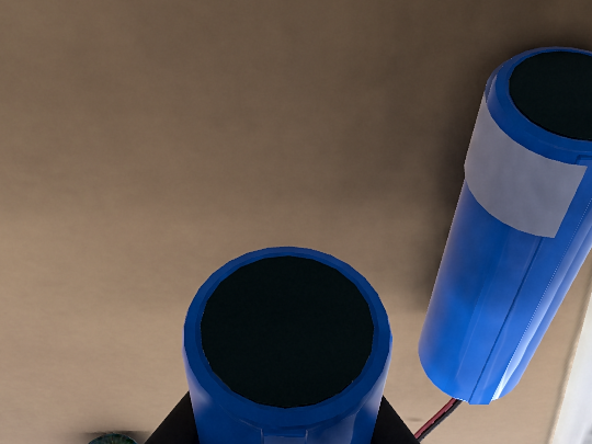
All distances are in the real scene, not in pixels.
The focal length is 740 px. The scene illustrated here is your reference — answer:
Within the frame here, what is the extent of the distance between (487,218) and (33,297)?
10.4cm

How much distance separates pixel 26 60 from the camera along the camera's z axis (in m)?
0.112

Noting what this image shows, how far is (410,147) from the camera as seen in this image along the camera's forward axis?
125 mm

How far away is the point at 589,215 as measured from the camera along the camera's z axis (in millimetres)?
104

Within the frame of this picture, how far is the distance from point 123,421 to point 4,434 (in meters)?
0.041

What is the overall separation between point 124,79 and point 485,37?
5.5 centimetres

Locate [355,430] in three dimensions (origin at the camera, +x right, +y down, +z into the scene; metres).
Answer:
(0.006, 0.021, 0.076)

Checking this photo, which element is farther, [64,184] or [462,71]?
[64,184]

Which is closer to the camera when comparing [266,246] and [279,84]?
[279,84]

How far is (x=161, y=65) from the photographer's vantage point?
0.112 metres

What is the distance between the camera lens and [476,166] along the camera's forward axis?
108 mm

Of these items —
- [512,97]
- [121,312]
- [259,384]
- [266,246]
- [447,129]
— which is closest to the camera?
[259,384]

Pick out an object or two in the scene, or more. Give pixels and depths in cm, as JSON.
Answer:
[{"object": "blue battery", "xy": [305, 321], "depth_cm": 7.6}]

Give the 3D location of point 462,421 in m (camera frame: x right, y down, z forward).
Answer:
(0.047, 0.057, 0.211)

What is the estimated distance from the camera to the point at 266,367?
0.073 metres

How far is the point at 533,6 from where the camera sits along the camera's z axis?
0.337 ft

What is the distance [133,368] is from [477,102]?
117 mm

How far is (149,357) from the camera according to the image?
18.5 cm
